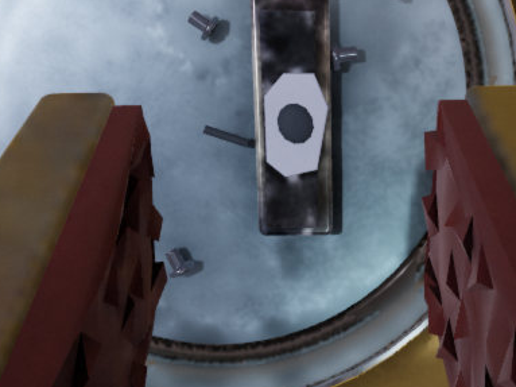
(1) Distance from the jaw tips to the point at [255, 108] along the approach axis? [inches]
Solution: Around 2.8 in to go.
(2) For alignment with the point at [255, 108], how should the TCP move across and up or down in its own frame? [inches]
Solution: Go 0.2 in to the left and 0.8 in down.
